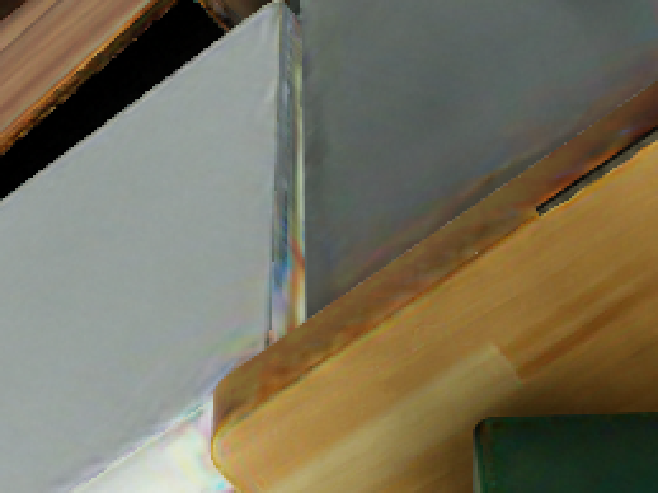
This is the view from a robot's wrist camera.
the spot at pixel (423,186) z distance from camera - 211 millimetres
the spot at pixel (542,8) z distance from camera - 234 millimetres
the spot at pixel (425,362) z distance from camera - 181 millimetres
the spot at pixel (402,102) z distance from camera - 239 millimetres
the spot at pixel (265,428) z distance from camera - 185 millimetres
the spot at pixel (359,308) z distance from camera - 185 millimetres
